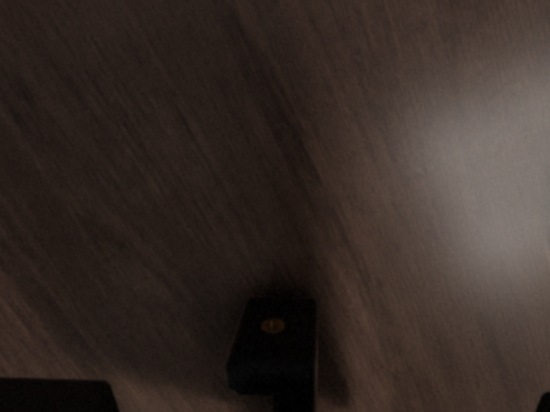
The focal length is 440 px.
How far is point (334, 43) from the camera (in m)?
0.119
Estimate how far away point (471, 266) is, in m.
0.141
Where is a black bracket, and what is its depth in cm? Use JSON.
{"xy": [281, 346], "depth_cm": 12.0}
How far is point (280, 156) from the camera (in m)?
0.130
